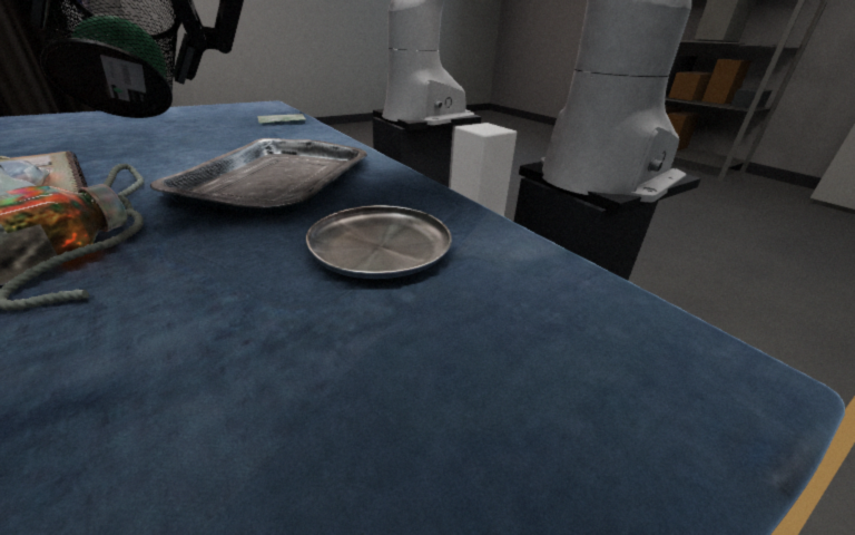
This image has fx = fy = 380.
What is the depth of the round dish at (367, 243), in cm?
36.4
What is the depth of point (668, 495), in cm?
17.9
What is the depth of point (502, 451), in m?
0.20
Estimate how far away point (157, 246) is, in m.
0.36
